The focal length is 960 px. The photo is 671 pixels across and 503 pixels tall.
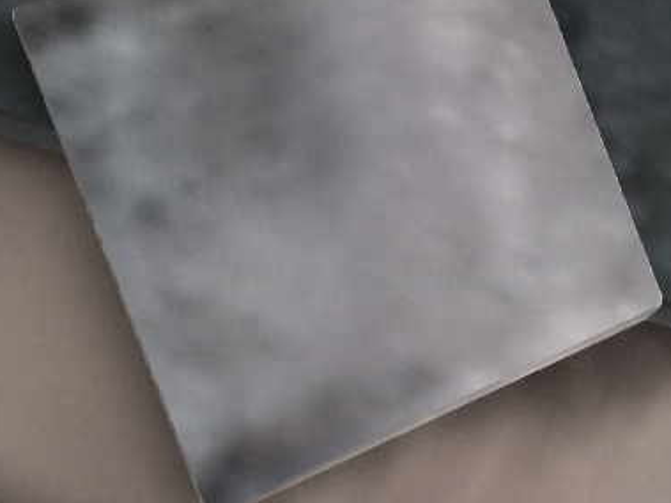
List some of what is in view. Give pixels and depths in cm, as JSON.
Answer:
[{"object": "grey square slab", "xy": [342, 220], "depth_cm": 16.5}]

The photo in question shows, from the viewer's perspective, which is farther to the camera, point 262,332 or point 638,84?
point 638,84

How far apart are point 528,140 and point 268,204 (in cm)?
4.8

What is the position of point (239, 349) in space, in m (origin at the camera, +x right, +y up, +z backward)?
(-0.015, -0.016, -0.157)

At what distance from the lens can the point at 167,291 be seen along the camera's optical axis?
0.525ft

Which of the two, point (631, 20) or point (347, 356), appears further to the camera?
point (631, 20)

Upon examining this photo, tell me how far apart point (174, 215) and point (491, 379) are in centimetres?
5.9

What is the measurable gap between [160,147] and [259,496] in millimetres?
61

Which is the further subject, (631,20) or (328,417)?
(631,20)

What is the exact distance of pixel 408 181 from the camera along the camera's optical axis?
0.550 ft

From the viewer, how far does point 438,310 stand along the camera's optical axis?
16.0 cm

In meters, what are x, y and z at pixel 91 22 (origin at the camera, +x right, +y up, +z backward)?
(-0.043, 0.041, -0.177)

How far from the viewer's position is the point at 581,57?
0.185 m

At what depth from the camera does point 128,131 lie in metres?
0.170

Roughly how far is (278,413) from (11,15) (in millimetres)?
92

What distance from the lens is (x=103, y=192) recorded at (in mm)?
166

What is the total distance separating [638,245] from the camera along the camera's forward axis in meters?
0.164

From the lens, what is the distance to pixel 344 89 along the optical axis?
0.174m
